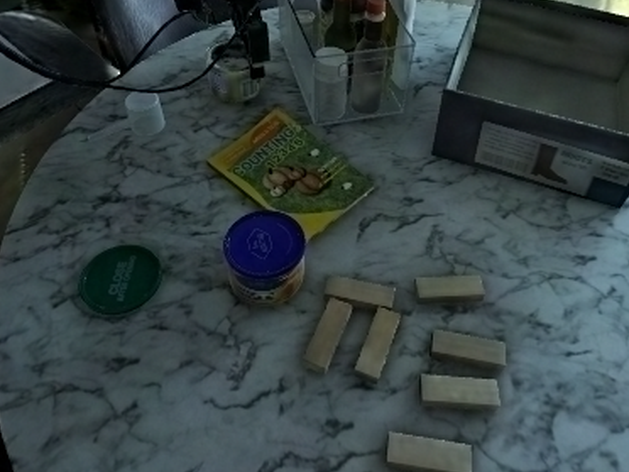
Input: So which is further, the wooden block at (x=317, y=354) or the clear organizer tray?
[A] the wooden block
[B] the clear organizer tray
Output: B
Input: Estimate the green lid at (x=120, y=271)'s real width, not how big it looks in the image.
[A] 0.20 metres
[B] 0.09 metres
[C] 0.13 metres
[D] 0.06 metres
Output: B
